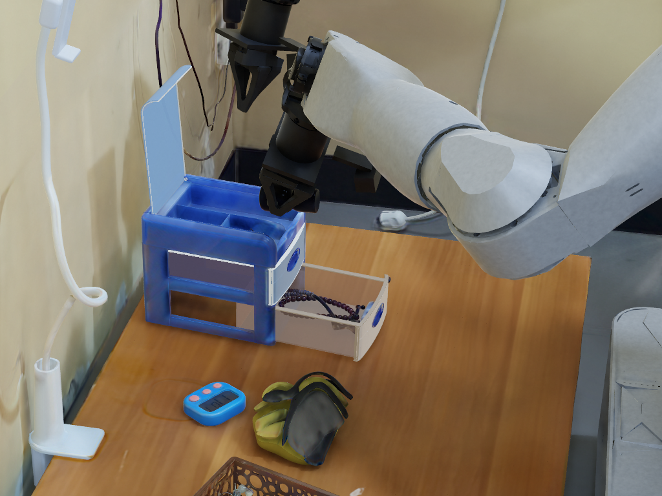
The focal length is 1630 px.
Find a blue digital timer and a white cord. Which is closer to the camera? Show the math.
Blue digital timer: pixel (219, 405), depth ≈ 197.4 cm
White cord: pixel (485, 71), depth ≈ 273.8 cm
Comparison: 197.4 < 273.8
Closer to the camera: blue digital timer
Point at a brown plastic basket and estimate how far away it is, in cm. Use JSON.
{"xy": [233, 464], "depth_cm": 179.8}
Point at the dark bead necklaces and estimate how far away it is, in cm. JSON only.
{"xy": [309, 295], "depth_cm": 219.2}
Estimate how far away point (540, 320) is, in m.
2.18
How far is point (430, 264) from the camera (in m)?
2.30
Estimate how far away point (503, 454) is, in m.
1.93
